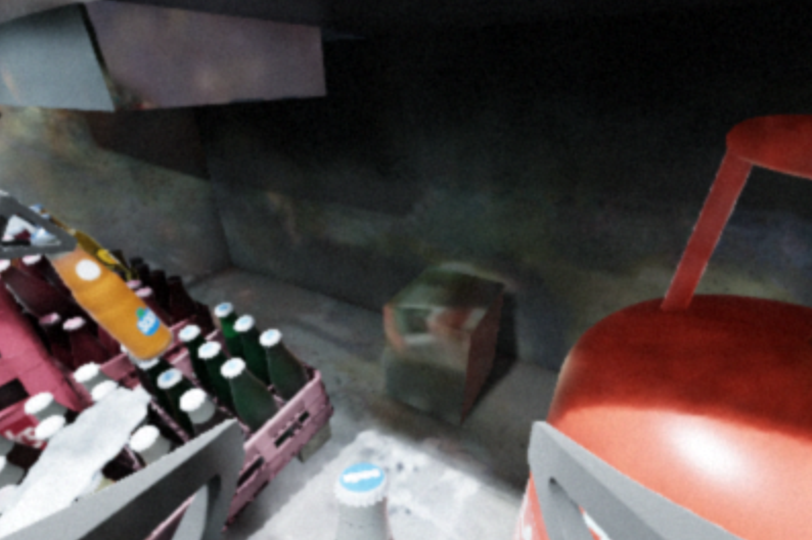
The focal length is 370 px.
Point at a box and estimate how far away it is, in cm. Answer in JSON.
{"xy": [453, 361], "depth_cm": 64.0}
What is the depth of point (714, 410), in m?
0.22
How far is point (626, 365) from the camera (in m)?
0.27
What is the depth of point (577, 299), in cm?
73.7
